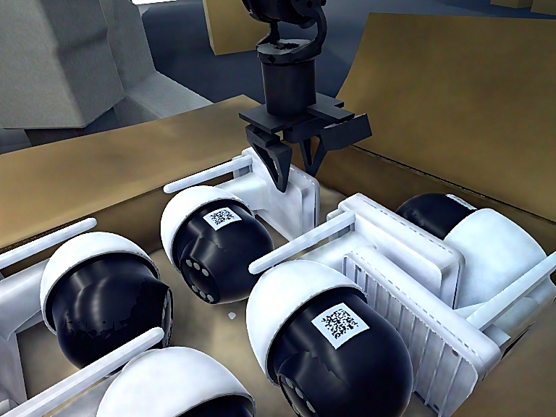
The front-to-back separation from the surface at [535, 195] back to the surface at [401, 53] is 15.2 cm.
The range from the camera to the surface at [243, 368] is 37.1 cm.
The range offset of the surface at [512, 82] beyond the surface at [420, 354] is 13.1 cm.
Relative to the camera, the surface at [331, 216] sits at a depth of 40.4 cm.
The camera sees the surface at [181, 171] at a depth of 52.3 cm.
